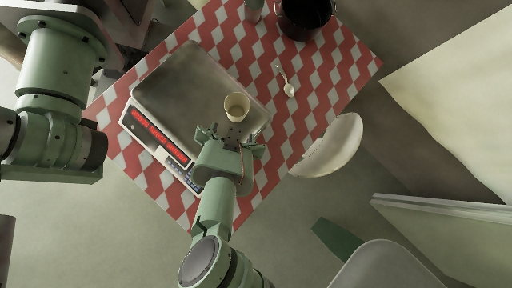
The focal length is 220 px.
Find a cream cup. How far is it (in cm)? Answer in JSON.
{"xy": [241, 106], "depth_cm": 61.9}
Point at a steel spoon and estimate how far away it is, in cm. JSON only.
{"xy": [289, 90], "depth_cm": 75.6}
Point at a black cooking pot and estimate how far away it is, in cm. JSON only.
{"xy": [294, 20], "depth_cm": 79.1}
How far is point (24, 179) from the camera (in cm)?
33.0
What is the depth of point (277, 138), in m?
0.736
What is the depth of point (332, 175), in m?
1.517
